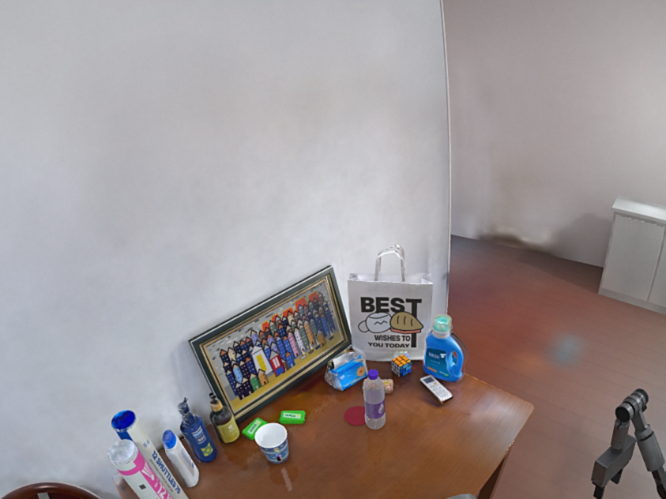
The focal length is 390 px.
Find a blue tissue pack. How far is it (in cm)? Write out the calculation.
Pixel: (354, 368)
Edge pixels: (327, 382), (364, 357)
Size in the image = √((364 - 327)² + (382 - 357)²) = 45 px
Actual size ≈ 15.9 cm
Distance from the camera = focal length × actual size / size in the image = 390 × 15.9 / 45 = 137.8 cm
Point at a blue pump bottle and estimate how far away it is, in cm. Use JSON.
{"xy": [201, 442], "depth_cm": 99.8}
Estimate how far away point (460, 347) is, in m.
1.232
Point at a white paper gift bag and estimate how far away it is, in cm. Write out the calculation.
Pixel: (400, 318)
Edge pixels: (348, 301), (431, 304)
Size in the image = √((431 - 348)² + (304 - 301)²) = 83 px
Actual size ≈ 29.2 cm
Distance from the camera = focal length × actual size / size in the image = 390 × 29.2 / 83 = 137.2 cm
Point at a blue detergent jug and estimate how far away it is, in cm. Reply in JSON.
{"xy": [444, 369], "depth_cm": 127.6}
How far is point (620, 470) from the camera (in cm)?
77.0
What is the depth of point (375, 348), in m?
1.424
